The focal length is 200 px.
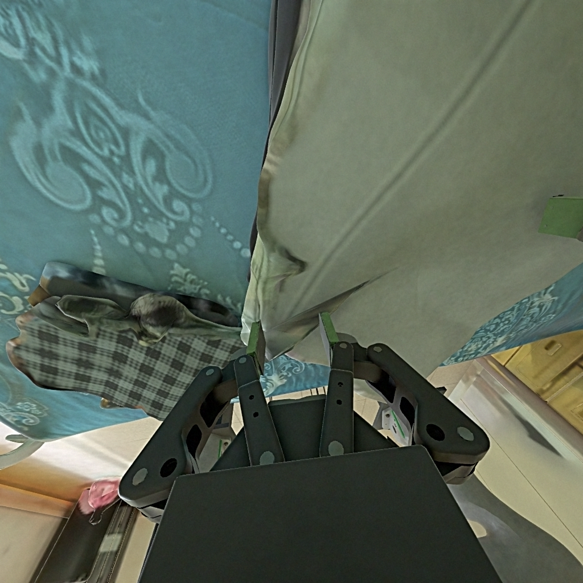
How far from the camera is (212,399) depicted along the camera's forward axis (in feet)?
0.386

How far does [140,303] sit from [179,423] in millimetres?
266

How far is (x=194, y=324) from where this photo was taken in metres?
0.312

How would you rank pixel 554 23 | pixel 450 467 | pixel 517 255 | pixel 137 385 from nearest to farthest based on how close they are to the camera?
1. pixel 450 467
2. pixel 554 23
3. pixel 517 255
4. pixel 137 385

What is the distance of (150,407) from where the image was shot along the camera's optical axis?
383 millimetres

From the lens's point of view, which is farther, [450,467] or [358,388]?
[358,388]

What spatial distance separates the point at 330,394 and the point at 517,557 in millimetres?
699

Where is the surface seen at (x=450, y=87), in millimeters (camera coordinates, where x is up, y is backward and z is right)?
(115, -110, 90)

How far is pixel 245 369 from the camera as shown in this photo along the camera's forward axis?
114 millimetres

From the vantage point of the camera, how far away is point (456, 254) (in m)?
0.164

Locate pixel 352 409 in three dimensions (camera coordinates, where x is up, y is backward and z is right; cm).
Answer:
(-5.0, -8.3, 2.6)

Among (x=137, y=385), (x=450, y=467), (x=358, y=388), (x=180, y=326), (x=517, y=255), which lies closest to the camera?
(x=450, y=467)

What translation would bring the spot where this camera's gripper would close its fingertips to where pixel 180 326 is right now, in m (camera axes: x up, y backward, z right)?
(-0.025, -0.136, -0.172)

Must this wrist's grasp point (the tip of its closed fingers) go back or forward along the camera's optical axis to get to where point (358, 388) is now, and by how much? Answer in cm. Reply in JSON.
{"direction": "forward", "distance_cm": 7.5}

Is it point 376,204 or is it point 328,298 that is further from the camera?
point 328,298

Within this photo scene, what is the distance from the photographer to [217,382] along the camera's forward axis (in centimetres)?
11.2

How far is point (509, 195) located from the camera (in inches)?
5.45

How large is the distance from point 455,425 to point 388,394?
3.9cm

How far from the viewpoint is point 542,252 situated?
0.160m

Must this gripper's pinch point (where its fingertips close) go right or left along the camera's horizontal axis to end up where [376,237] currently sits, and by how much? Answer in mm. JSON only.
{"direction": "right", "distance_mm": 67}

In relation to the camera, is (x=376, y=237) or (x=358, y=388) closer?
(x=376, y=237)

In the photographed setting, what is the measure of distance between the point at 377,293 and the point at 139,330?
0.339 m

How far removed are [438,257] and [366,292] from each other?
64 millimetres

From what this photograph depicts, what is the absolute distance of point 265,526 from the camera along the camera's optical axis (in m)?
0.030

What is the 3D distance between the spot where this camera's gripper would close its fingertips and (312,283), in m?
0.041

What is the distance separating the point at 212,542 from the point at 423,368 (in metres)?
0.270

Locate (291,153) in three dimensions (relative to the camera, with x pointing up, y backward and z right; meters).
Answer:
(0.092, -0.130, 0.000)
